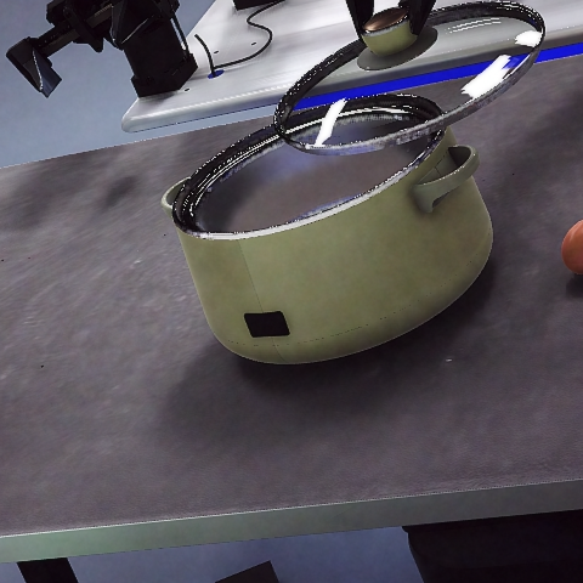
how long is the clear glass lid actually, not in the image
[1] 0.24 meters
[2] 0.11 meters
[1]

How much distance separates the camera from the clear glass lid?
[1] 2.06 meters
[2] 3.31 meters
[1]

